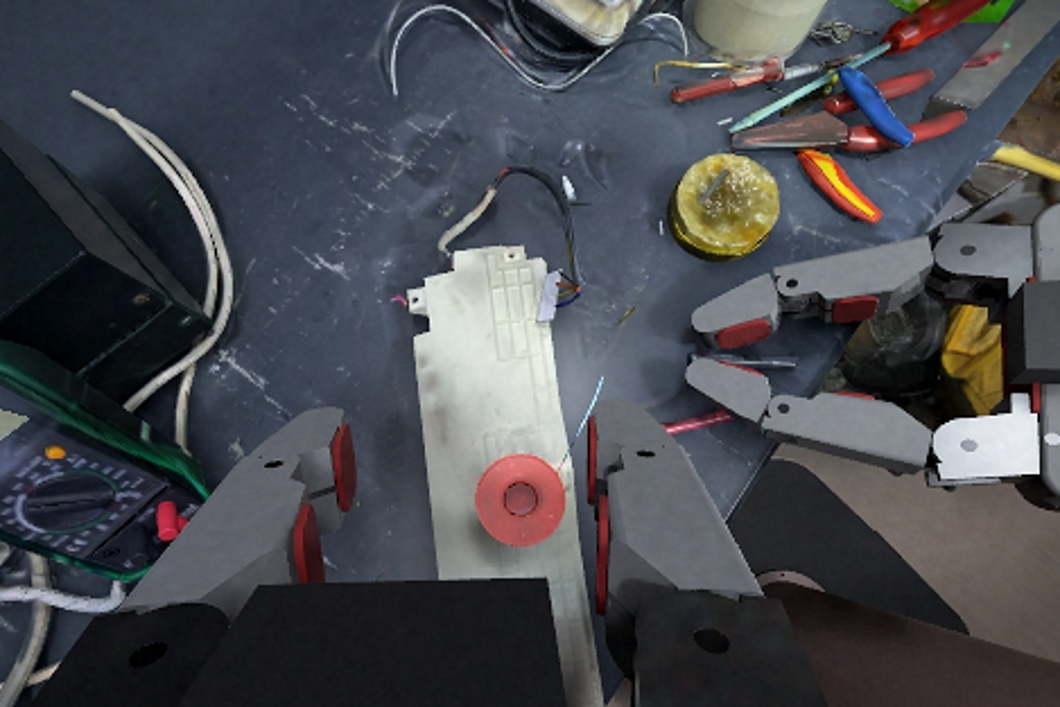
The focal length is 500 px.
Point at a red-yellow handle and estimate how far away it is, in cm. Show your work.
Position in the image: (839, 190)
Opposite edges: (804, 151), (876, 223)
Span in pixels = √((876 - 804)² + (223 - 151)²) = 102 px
Physical span ≈ 7.3 cm
Depth = focal length × physical span / span in pixels = 500 × 7.3 / 102 = 35.8 cm
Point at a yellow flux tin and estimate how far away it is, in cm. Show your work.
Position in the image: (706, 227)
Opposite edges: (694, 254), (753, 160)
Span in pixels = √((753 - 694)² + (254 - 160)²) = 111 px
Physical span ≈ 7.7 cm
Depth = focal length × physical span / span in pixels = 500 × 7.7 / 111 = 34.7 cm
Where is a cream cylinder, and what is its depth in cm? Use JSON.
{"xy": [749, 12], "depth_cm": 35.5}
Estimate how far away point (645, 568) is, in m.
0.11
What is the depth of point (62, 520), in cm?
25.3
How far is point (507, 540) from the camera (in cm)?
24.2
